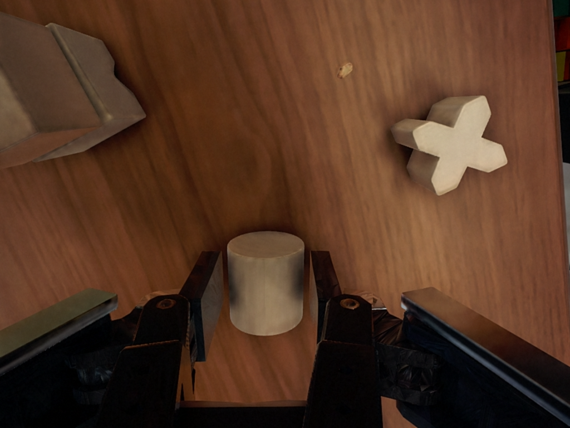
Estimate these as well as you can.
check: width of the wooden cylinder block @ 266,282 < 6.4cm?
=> Yes.
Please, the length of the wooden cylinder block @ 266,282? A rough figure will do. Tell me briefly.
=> Taking its longest dimension, the wooden cylinder block @ 266,282 measures about 4cm.
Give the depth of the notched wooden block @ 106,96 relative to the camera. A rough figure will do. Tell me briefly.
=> The estimated depth of the notched wooden block @ 106,96 from the camera is 11cm.
